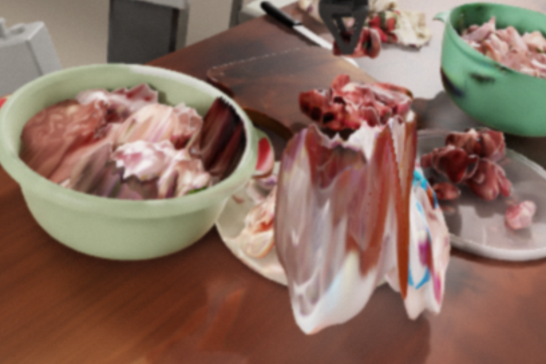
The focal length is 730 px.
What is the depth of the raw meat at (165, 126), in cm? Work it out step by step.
Actual size ≈ 11.0 cm
Edges: (105, 129), (201, 125)
Size in pixels = √((201 - 105)² + (129 - 125)²) = 96 px
Depth = focal length · actual size / size in pixels = 730 · 11.0 / 96 = 83.6 cm
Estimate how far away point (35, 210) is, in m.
0.77
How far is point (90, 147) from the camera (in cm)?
81.0
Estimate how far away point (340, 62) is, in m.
1.24
